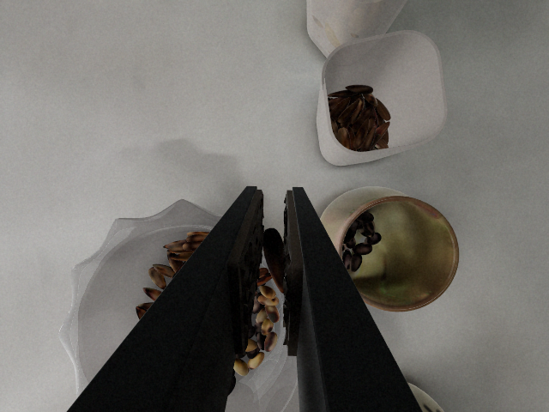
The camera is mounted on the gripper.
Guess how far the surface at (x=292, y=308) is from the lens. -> approximately 38 mm
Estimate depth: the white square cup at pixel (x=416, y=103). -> approximately 129 mm
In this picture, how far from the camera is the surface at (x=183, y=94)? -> approximately 185 mm
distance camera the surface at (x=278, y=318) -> approximately 162 mm
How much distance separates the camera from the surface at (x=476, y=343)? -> approximately 169 mm
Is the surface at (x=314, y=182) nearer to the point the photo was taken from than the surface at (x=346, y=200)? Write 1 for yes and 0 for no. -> 0
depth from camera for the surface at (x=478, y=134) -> approximately 165 mm
